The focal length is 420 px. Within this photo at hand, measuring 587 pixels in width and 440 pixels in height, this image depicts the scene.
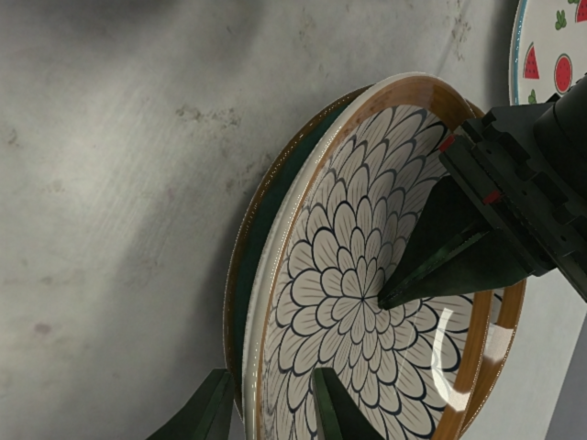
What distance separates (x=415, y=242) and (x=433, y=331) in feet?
0.30

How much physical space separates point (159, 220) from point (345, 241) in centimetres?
8.2

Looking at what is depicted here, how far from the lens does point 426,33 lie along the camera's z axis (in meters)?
0.26

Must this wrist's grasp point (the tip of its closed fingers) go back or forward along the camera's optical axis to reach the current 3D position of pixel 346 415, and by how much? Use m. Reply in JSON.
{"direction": "back", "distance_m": 0.028}

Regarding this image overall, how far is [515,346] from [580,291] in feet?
0.86

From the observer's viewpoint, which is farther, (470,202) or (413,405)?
(413,405)

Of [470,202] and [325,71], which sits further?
[325,71]

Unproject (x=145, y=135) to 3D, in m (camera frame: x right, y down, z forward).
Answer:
(-0.060, -0.034, 0.169)

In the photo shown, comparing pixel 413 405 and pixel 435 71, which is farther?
pixel 435 71

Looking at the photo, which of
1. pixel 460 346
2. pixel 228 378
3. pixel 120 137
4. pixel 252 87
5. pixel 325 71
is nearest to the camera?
pixel 228 378

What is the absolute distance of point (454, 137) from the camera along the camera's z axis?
166 millimetres

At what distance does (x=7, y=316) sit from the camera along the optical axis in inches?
5.88

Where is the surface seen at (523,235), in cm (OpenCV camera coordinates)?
(8.5, 0.6, 15.5)

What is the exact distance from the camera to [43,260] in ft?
0.50

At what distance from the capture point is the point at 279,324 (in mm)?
161

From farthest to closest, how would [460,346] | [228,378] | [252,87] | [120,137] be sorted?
[460,346]
[252,87]
[120,137]
[228,378]

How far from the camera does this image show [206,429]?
9.9cm

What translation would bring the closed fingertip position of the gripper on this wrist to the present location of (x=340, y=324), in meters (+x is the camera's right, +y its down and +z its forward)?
(0.029, -0.013, 0.061)

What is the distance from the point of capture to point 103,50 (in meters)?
0.16

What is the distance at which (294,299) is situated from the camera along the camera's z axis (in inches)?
6.71

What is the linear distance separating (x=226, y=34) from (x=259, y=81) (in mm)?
24

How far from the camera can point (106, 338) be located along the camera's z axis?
170 mm

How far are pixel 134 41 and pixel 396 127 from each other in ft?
0.37

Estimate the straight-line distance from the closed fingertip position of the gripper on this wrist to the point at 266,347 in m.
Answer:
0.02

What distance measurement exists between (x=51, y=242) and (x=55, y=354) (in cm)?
4.3

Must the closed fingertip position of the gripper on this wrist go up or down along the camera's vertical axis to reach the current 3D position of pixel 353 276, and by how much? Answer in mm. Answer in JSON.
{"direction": "up", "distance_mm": 34}

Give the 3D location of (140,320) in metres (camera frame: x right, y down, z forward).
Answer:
(-0.064, 0.042, 0.177)
